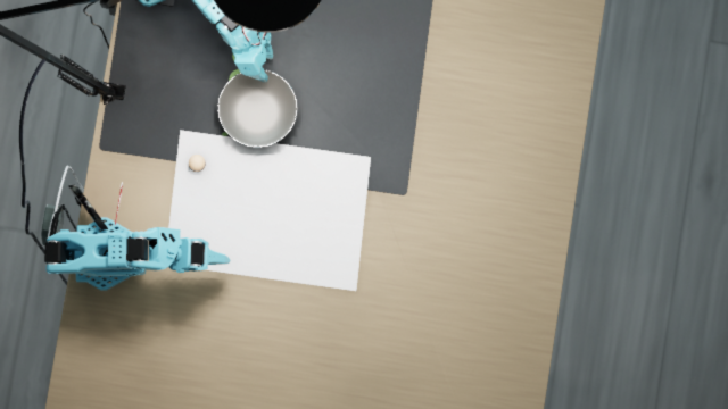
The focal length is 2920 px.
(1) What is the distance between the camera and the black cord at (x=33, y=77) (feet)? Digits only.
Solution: 13.5
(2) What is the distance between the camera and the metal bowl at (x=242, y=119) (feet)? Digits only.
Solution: 14.8
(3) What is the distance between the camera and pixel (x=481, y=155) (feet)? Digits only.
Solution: 14.8
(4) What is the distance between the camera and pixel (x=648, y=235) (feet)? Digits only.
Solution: 17.3
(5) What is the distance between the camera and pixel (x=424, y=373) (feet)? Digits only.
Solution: 14.7
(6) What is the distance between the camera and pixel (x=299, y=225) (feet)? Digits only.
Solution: 14.7
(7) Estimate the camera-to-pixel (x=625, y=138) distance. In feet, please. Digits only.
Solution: 17.4
